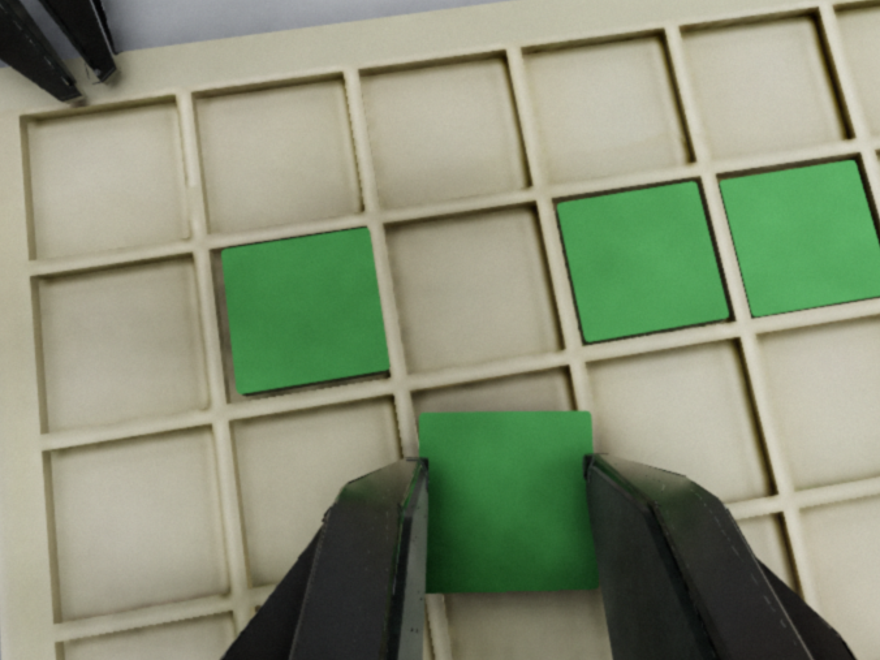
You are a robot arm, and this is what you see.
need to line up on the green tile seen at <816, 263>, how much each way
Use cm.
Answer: 5.4 centimetres to the right, then 2.1 centimetres up.
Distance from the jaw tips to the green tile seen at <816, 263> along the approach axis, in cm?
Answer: 2.8 centimetres.
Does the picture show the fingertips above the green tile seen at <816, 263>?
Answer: No.
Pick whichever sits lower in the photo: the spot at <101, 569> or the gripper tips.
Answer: The spot at <101, 569>.
